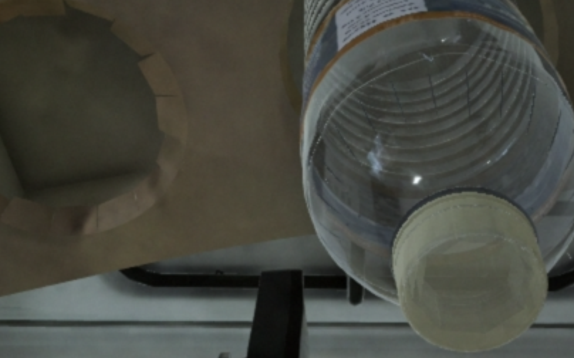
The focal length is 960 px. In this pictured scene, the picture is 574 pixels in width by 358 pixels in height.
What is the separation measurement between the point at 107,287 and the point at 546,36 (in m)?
0.243

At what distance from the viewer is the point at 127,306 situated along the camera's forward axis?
44.8cm

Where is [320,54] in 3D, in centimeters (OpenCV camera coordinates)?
(0.8, -3.0, 23.3)

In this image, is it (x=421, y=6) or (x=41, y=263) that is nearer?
(x=421, y=6)

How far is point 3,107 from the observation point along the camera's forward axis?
372mm

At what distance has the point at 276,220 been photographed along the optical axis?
0.311 meters

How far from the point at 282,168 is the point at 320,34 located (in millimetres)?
64

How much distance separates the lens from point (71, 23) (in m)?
0.356

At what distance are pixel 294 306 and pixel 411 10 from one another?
0.095 meters

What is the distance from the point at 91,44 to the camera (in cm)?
36.0

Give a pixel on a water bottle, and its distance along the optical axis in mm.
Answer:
(448, 66), 191 mm

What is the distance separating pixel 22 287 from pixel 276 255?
0.151 meters

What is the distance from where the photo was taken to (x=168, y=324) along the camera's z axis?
0.454 metres

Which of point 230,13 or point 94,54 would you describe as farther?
point 94,54

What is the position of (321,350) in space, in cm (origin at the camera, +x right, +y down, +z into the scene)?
(1.6, 7.7, 43.2)

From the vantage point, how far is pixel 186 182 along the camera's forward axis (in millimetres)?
308

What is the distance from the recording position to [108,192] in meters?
0.373

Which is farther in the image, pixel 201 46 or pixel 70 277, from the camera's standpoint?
pixel 70 277
